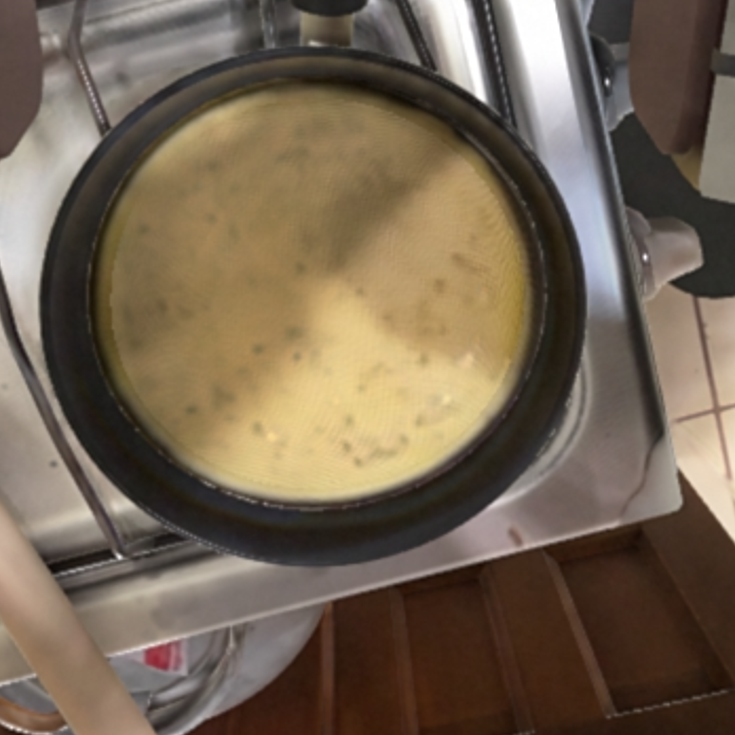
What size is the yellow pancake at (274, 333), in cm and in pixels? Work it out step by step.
Physical span ≈ 12.2 cm
Edge pixels: (158, 450), (472, 136)
Apparent span = sqrt((472 - 158)^2 + (450 - 136)^2) = 444 px
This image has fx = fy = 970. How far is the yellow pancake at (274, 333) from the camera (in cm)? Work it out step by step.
Depth = focal length * physical span / apparent span = 970 * 12.2 / 444 = 26.7 cm
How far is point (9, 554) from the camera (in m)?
0.308
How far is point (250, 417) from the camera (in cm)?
26.9
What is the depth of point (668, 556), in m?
0.997
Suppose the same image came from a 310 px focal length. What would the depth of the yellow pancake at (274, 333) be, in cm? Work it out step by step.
Depth = focal length * physical span / apparent span = 310 * 12.2 / 444 = 8.5 cm
